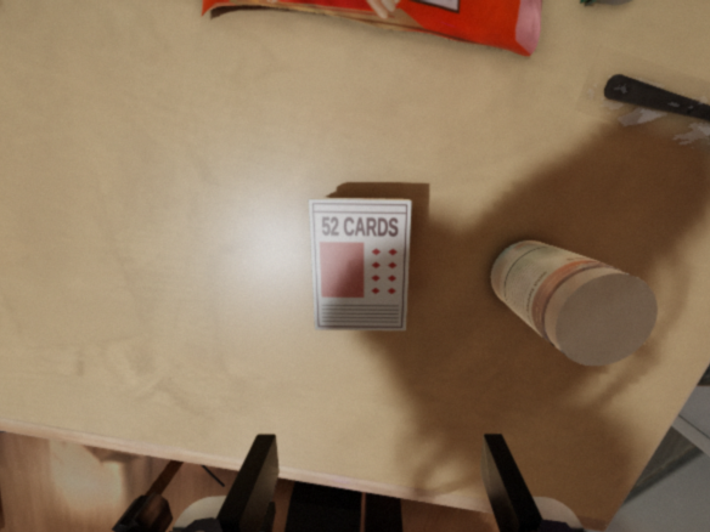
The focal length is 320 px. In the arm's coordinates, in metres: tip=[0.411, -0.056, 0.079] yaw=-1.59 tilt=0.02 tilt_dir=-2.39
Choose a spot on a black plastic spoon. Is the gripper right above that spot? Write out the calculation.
Black plastic spoon: at (615, 83)
Where the gripper would land: (377, 310)
Error right in the image ≈ 0.169 m
Error up in the image ≈ 0.173 m
Image right, in the arm's axes = (cos(yaw), sin(yaw)) = (cos(-1.59), sin(-1.59)) = (-0.019, -1.000)
Image up, in the arm's axes = (-sin(yaw), cos(yaw)) = (1.000, -0.019)
Move = error right · image right + error up · image up = 0.169 · (-0.019, -1.000) + 0.173 · (1.000, -0.019) = (0.170, -0.172) m
Target = tip + move = (0.411, -0.056) + (0.170, -0.172) = (0.581, -0.228) m
Length of the move = √(0.170² + (-0.172)²) = 0.242 m
Lined up (within 0.02 m)? 0.242 ≥ 0.02, so no
